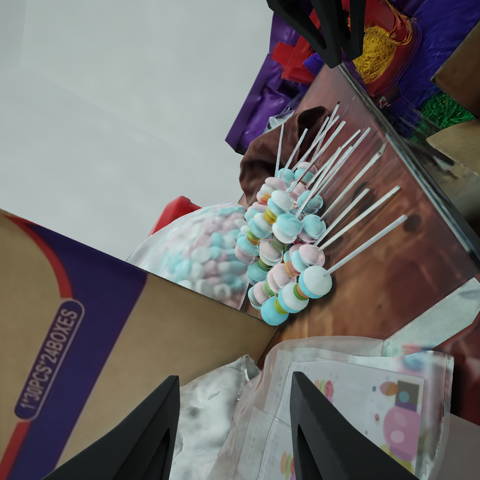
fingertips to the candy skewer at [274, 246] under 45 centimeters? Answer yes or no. yes
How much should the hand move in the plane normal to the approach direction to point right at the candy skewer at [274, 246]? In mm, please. right by 33 millimeters; down by 45 millimeters
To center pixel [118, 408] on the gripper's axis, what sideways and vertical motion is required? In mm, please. left by 127 millimeters; down by 200 millimeters
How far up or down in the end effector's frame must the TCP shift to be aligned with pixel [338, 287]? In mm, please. down by 52 millimeters
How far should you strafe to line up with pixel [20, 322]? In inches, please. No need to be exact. left by 8 inches
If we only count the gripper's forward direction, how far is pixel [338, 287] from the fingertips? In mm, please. 169 millimeters
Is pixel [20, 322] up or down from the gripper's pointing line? down
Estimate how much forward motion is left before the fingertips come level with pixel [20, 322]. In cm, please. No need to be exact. 18 centimeters
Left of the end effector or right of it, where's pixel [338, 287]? right
